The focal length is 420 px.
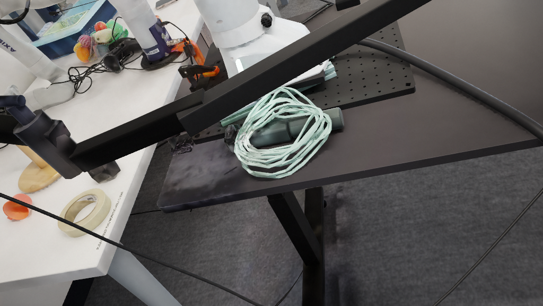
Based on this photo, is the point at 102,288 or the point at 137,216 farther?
the point at 137,216

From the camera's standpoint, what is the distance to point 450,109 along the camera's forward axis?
0.697m

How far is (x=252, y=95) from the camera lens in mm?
351

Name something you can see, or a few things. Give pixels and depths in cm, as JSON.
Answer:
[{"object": "toy dish rack", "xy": [58, 28], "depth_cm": 183.6}]

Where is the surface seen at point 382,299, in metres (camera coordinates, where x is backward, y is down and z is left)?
(-1.321, 0.461, -0.349)

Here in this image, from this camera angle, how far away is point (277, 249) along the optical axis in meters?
1.608

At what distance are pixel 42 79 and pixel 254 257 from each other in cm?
111.7

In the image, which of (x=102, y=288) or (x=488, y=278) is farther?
(x=102, y=288)

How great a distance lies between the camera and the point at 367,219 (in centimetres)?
155.3

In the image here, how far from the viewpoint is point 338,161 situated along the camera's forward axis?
0.705 metres

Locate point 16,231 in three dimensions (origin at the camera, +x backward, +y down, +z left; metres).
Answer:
(-0.993, 0.185, 0.602)

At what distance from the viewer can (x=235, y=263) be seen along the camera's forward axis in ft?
5.355

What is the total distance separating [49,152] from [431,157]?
0.518m

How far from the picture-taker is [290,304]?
1424 mm

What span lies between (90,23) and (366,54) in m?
1.383

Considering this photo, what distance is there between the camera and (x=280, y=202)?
117.4 centimetres

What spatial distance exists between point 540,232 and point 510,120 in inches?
33.56

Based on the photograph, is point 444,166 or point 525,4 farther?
point 444,166
